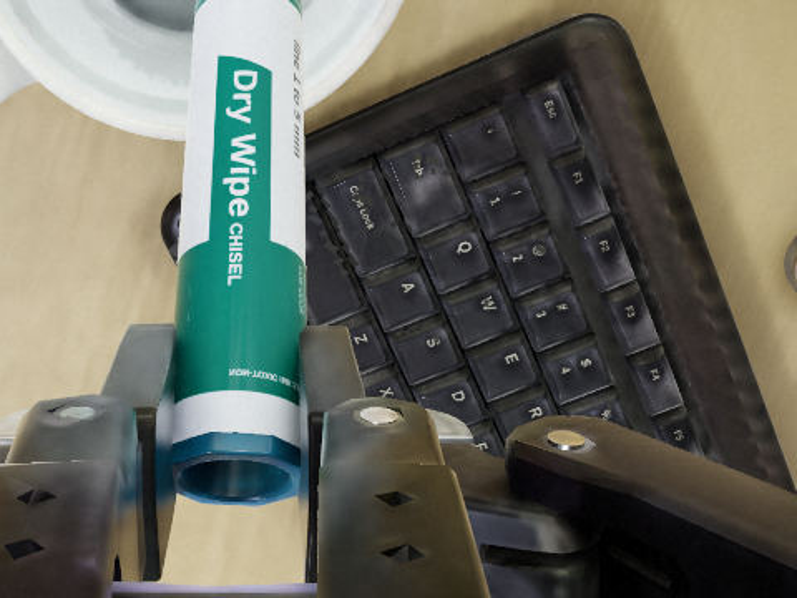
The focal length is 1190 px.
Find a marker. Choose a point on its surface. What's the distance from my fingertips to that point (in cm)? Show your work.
Where the fingertips would meet: pixel (238, 390), depth ≈ 17.0 cm
Marker: pixel (234, 44), depth ≈ 18.2 cm
Forward = object depth − fingertip depth = 18.2 − 17.0 = 1.2 cm
Right of the fingertips ≈ -0.1 cm
Down from the fingertips ≈ -5.2 cm
Straight-line distance = √(forward² + right² + down²) = √(1.2² + (-0.1)² + (-5.2)²) = 5.3 cm
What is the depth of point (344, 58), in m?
0.23
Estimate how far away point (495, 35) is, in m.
0.34
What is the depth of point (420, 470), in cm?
9.9
